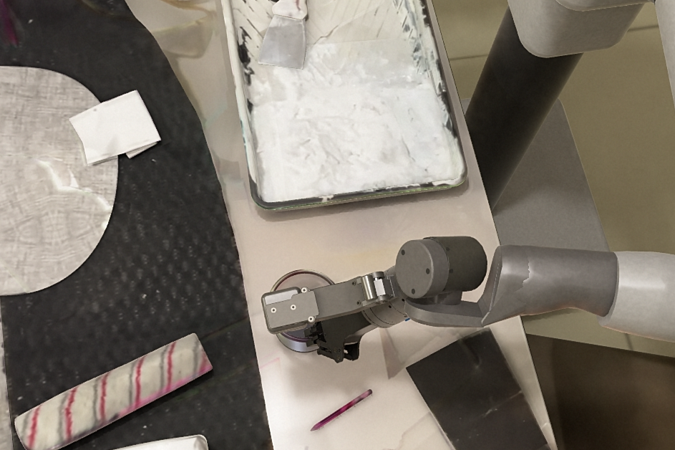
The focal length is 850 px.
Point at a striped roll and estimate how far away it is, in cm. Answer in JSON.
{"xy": [151, 383], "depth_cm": 103.1}
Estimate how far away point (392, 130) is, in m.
1.214
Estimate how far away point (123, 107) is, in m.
1.182
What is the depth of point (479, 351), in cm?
115.2
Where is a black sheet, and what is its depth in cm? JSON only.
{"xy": [488, 445], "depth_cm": 110.8}
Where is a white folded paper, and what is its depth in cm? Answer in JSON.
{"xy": [111, 117], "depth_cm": 117.8}
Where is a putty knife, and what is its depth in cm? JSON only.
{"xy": [288, 23], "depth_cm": 123.0}
